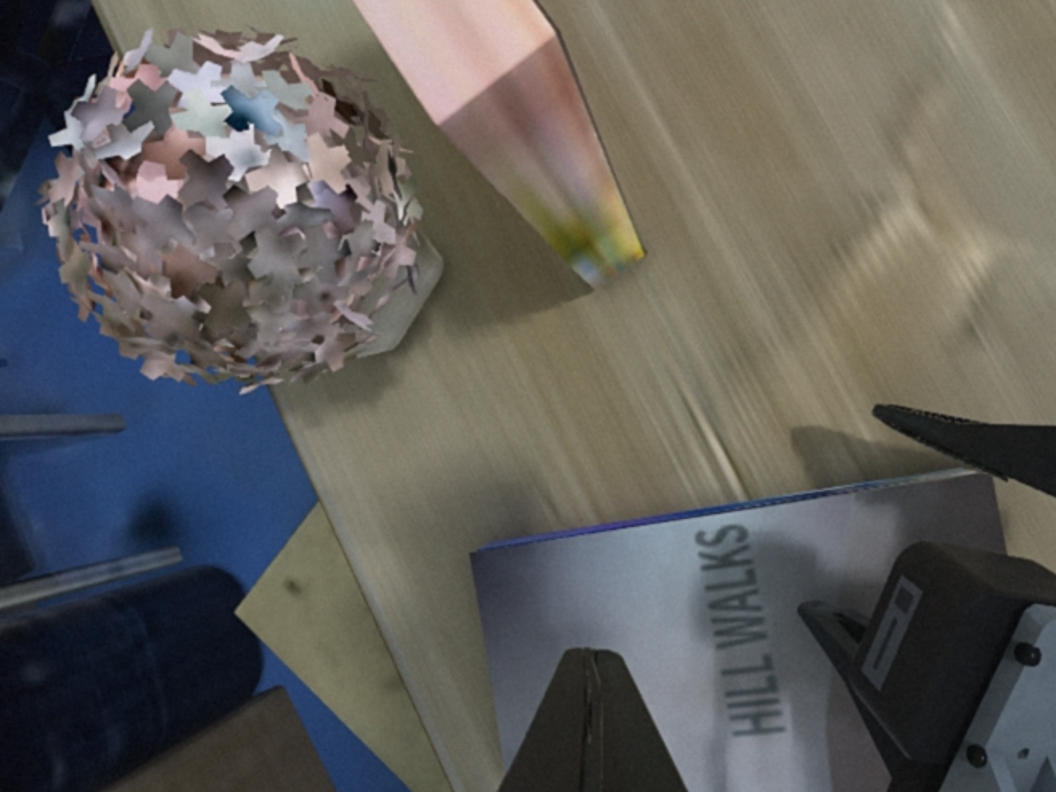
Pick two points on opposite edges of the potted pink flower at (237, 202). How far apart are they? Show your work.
Real size ~ 11.4 cm
Edge pixels: (61, 265), (400, 145)
Apparent size = sqrt((400 - 61)**2 + (265 - 145)**2) = 360 px
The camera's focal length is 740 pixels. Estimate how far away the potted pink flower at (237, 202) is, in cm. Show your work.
Depth = focal length * real size / apparent size = 740 * 11.4 / 360 = 23.4 cm
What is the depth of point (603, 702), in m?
0.08
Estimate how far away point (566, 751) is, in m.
0.07
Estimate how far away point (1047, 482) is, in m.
0.20
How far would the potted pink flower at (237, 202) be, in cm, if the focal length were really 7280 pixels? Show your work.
Depth = focal length * real size / apparent size = 7280 * 11.4 / 360 = 230.5 cm
